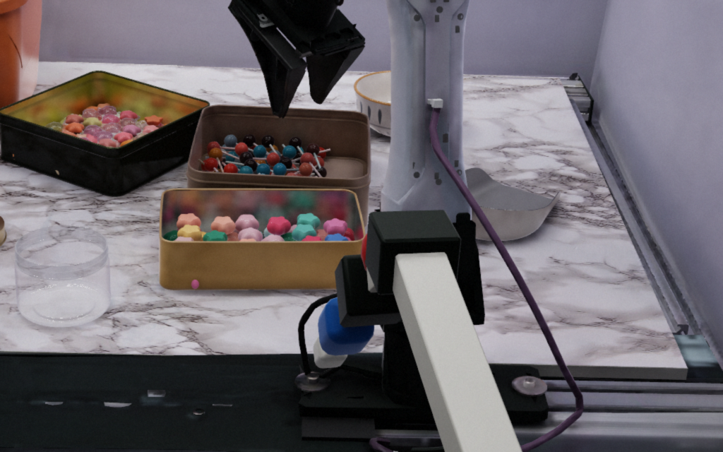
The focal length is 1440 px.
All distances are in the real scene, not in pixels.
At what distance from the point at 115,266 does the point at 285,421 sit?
30.5cm

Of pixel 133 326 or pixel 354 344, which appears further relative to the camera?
pixel 133 326

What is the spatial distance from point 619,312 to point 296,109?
45.0cm

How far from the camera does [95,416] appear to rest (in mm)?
1129

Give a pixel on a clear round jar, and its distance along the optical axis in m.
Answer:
[53,277], 1.228 m

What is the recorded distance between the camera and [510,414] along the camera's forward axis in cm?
113.9

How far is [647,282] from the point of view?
138.2cm

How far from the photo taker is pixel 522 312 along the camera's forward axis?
1.318 metres

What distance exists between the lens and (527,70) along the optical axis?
1.920 metres

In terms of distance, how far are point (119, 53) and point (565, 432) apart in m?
0.959

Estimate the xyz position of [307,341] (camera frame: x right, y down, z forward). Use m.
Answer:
(-0.047, 0.101, 1.253)

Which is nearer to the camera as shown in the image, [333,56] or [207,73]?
[333,56]

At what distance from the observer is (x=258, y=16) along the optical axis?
1.395 metres

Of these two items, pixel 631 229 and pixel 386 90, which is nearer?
pixel 631 229

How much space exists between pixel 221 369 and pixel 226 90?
2.139 feet

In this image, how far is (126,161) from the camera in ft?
4.876

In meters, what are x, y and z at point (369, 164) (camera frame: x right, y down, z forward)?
(0.008, -0.062, 1.454)

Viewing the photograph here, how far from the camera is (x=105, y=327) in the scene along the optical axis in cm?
125.7
